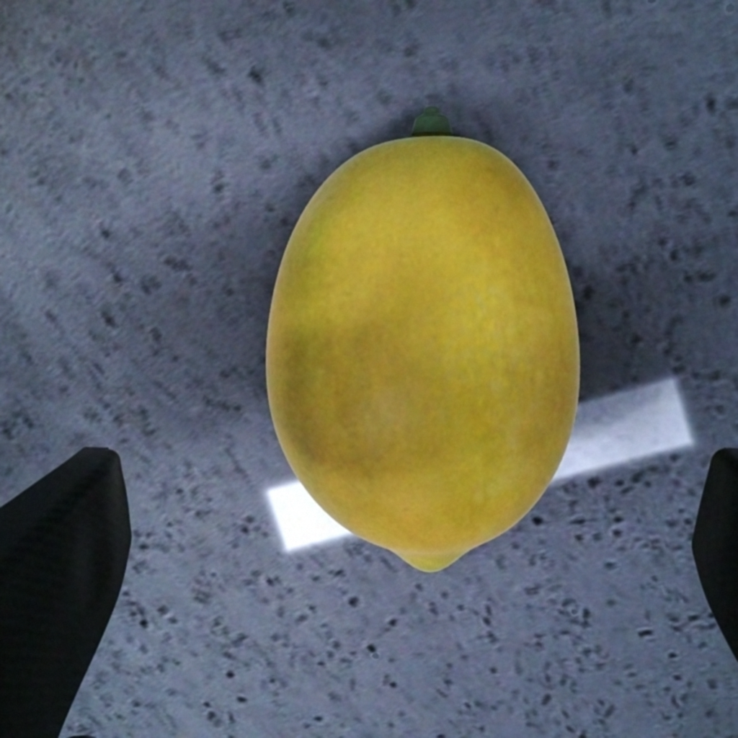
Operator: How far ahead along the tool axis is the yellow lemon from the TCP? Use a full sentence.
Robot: Depth-wise, along the approach, the yellow lemon lies in front of the fingers by 2.1 centimetres.
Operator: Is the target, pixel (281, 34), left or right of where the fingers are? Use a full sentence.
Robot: With respect to the fingers, pixel (281, 34) is located on the left.
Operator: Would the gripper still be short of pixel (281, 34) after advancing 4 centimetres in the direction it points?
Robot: Yep
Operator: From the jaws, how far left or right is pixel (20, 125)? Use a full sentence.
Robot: To be in line with pixel (20, 125), the fingertips should slide 9.9 centimetres to the left.
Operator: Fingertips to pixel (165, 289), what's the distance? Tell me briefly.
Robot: Pixel (165, 289) lies roughly 10.2 centimetres from the fingertips.
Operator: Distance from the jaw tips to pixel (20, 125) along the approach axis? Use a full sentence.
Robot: To be level with pixel (20, 125), the gripper must still advance 9.7 centimetres.
